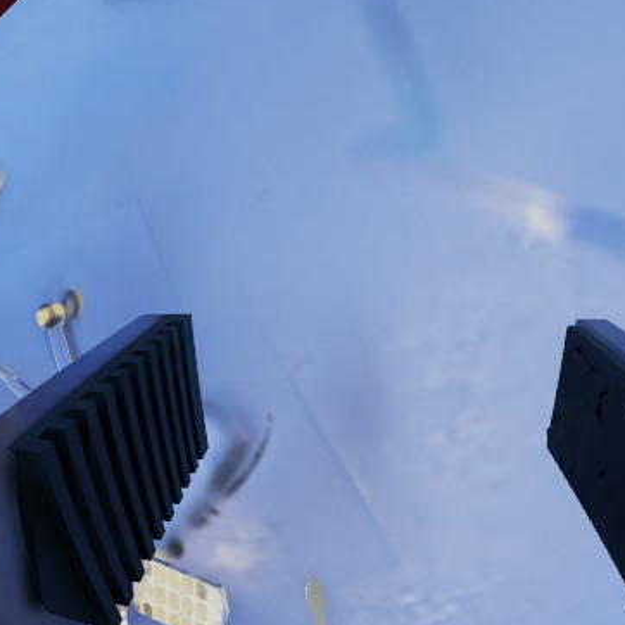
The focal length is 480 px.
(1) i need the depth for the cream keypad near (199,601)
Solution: 17.6 centimeters
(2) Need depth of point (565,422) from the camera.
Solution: 6.4 centimeters
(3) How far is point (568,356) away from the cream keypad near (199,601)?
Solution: 18.5 centimeters
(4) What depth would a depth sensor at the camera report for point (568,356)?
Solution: 6.5 centimeters
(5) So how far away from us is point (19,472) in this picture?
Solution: 3.5 centimeters
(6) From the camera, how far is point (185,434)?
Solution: 7.0 centimeters
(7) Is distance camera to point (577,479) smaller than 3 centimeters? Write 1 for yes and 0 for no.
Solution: 0
